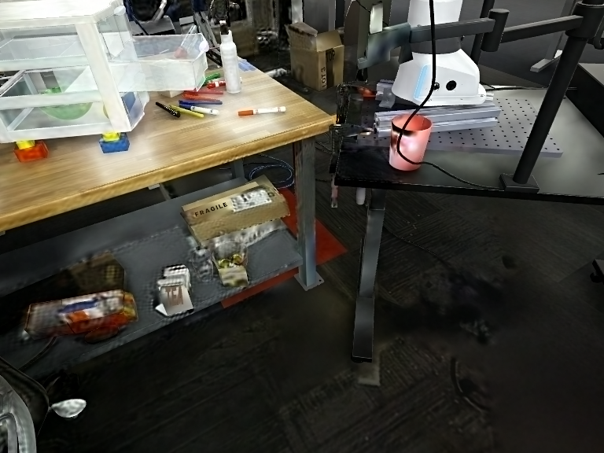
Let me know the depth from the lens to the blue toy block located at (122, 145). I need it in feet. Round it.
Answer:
That's 3 feet.
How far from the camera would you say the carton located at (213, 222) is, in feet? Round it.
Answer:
It's about 5 feet away.
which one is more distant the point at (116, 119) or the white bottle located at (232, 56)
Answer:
The white bottle located at (232, 56) is the more distant one.
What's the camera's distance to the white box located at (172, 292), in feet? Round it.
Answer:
It's roughly 4 feet from the lens.
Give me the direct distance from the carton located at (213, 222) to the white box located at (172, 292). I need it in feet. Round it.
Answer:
1 foot
